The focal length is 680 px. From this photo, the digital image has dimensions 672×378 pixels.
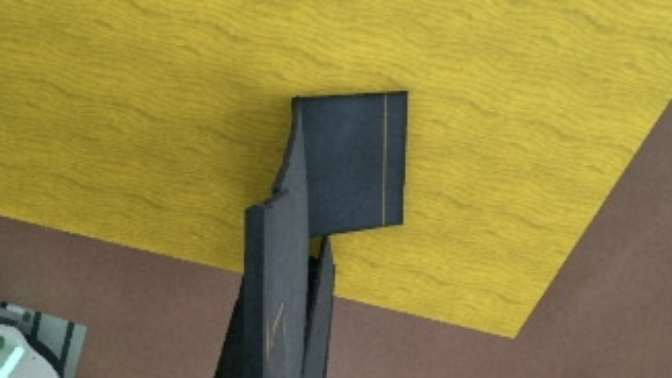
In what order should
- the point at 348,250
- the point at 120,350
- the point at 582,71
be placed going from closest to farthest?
the point at 582,71
the point at 348,250
the point at 120,350

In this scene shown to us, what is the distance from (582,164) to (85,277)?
50.9cm

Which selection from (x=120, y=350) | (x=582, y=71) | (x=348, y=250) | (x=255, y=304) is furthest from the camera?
(x=120, y=350)

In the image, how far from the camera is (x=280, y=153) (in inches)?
21.38

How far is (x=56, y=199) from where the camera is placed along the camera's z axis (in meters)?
0.563

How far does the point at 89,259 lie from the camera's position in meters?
0.710

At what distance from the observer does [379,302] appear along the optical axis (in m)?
0.624

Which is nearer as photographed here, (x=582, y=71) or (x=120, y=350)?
(x=582, y=71)

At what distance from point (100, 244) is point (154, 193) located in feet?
0.588

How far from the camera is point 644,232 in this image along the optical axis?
2.285ft

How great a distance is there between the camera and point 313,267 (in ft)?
1.908

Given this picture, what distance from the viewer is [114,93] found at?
51.5 centimetres

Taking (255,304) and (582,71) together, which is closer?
(255,304)

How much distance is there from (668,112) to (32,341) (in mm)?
707

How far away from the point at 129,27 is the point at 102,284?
0.343m

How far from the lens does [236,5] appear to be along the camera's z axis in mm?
483

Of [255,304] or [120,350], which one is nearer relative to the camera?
[255,304]

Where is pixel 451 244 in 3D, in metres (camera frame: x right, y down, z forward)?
(0.097, 0.049, 0.590)

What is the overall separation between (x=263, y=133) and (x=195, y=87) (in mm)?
62

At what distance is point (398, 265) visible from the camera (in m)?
0.601

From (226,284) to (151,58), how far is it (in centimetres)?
30.3

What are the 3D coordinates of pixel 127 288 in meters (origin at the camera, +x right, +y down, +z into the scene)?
(-0.233, 0.110, 0.731)

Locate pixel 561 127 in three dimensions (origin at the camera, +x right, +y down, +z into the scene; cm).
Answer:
(16.6, -4.5, 53.4)
